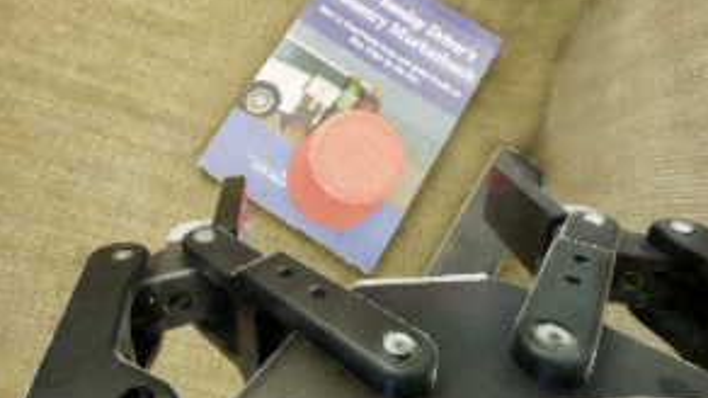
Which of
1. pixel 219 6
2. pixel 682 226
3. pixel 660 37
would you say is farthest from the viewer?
pixel 219 6

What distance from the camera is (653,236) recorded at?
0.404ft

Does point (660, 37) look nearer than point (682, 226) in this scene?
No

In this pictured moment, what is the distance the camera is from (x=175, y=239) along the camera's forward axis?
11.7 centimetres

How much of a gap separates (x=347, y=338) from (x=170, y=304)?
0.055 metres

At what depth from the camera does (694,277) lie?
0.125m

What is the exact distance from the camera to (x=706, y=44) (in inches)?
10.60

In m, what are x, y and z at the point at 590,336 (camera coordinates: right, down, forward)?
(0.037, 0.022, 0.079)

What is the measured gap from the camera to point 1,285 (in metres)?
0.287

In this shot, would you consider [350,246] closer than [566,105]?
Yes

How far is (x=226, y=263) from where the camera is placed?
0.324 ft

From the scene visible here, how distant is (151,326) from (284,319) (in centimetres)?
4.2

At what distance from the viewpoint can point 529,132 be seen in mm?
398

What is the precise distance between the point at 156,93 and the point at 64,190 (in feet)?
0.319

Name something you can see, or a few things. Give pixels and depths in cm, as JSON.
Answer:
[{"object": "purple book", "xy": [347, 37], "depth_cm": 36.4}, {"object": "red cup", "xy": [343, 144], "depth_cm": 26.5}]

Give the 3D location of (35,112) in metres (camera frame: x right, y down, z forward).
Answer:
(-0.235, -0.063, 0.303)

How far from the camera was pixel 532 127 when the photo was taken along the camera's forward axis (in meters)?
0.397

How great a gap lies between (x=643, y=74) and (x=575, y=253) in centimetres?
25.4
